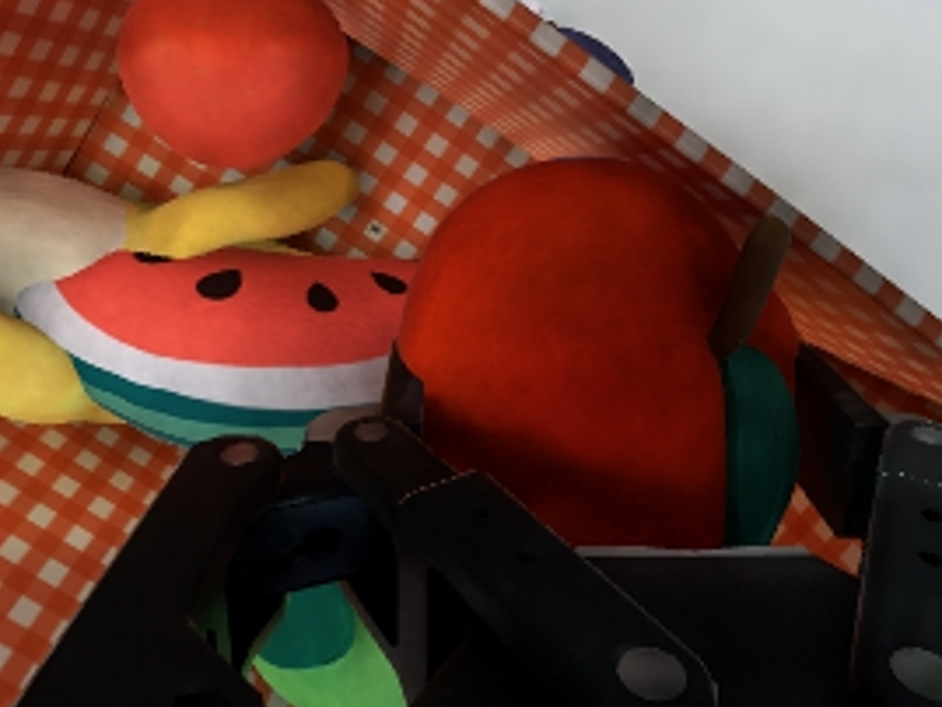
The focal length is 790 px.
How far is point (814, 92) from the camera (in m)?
0.24
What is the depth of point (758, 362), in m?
0.14
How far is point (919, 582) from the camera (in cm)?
8.3
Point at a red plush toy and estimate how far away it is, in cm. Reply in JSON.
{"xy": [253, 85], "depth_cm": 17.4}
